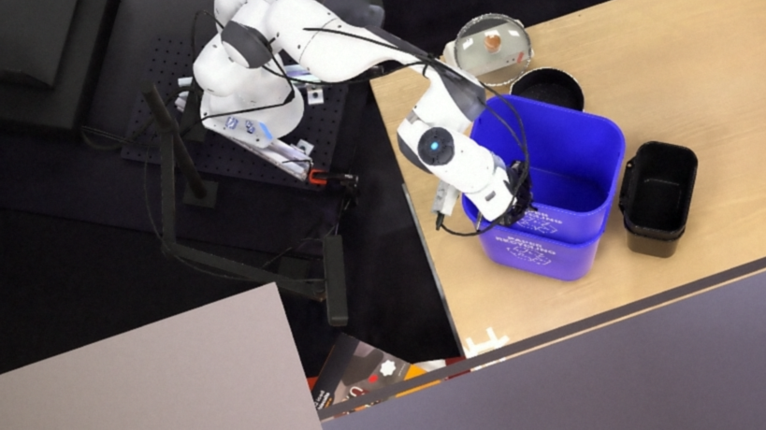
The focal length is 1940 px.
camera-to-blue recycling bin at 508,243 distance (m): 3.91
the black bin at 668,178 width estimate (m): 0.14
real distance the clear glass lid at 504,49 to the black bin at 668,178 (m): 0.45
